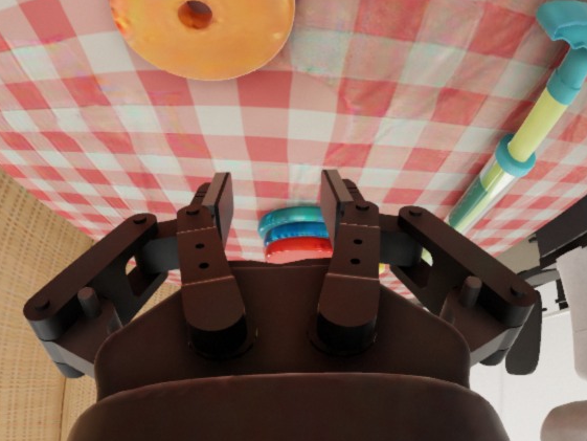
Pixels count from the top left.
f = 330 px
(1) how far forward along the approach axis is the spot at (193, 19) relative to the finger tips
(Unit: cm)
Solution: 2.0
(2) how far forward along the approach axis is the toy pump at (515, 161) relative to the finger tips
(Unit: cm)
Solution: 3.5
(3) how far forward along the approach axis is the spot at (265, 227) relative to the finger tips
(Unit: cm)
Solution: 15.9
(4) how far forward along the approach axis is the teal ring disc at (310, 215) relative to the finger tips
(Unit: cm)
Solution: 13.7
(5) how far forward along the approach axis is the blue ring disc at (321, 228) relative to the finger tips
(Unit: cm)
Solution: 12.9
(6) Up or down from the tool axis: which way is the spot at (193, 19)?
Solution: up
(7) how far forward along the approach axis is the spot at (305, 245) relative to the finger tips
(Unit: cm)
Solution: 12.1
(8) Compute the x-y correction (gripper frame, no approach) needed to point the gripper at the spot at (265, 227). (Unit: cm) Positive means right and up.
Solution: (-1.0, -11.4)
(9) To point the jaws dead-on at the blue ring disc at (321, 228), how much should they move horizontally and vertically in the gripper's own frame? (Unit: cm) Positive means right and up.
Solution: (4.4, -9.8)
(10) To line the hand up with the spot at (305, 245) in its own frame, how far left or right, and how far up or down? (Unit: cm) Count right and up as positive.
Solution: (2.8, -11.1)
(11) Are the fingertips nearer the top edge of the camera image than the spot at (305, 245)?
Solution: yes
